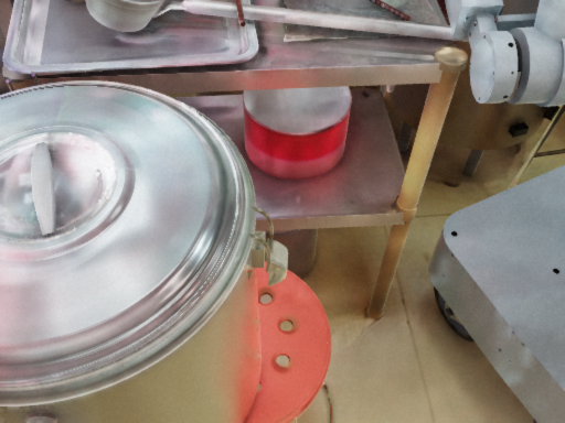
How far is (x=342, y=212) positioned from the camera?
106.8 cm

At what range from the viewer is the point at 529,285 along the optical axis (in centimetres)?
108.8

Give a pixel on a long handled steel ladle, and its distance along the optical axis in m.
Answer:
(385, 25), 0.809 m

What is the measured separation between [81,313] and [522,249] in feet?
3.031

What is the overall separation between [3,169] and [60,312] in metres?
0.178

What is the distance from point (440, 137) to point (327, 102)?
1.909 feet

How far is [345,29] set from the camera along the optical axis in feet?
2.738

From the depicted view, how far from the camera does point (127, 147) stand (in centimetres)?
58.1

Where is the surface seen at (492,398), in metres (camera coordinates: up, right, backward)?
(-0.425, 0.478, -1.307)

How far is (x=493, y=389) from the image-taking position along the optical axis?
51.96 inches

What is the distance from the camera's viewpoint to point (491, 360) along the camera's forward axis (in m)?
1.134

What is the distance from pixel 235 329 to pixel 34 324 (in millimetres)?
213

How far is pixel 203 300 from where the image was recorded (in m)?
0.509

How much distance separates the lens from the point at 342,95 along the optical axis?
3.537 ft

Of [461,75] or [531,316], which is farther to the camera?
[461,75]

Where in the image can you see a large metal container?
(127, 389)

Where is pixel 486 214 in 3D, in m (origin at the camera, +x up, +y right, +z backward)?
(-0.006, 0.422, -1.192)

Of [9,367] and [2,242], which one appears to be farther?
[2,242]

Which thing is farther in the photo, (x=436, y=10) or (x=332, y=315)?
(x=332, y=315)
